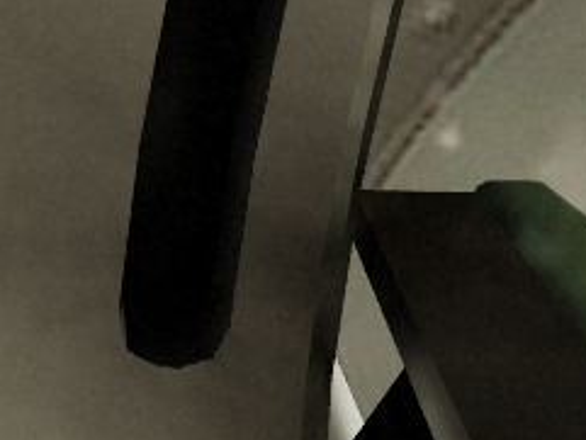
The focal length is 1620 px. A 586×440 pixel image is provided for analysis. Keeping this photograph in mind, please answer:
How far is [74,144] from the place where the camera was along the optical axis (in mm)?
68

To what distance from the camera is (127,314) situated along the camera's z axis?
76mm

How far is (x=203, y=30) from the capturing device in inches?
3.03

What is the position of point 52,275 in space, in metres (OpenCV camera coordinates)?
(-0.010, 0.002, 0.069)

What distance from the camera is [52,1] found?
2.62 inches

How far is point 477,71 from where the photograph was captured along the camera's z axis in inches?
7.26

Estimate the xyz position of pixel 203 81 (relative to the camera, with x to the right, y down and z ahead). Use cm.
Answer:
(-0.4, -0.7, 7.7)

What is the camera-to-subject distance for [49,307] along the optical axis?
2.72 inches

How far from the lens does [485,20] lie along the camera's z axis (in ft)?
0.601

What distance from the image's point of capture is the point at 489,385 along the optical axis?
0.224 ft

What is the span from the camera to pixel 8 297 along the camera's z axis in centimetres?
6.9
